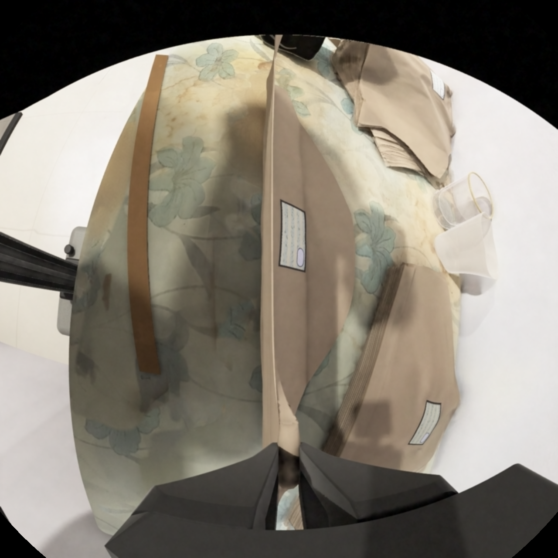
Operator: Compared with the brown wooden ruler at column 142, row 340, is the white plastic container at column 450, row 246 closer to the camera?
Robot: No.
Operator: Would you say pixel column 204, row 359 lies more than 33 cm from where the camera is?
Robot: No.
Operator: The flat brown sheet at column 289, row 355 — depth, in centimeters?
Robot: 27.1 cm.
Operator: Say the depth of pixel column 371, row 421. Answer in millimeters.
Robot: 267 mm.
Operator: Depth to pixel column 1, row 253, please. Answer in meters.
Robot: 0.278 m.
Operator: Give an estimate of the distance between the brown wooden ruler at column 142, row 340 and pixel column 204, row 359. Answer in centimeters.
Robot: 7.3 cm.
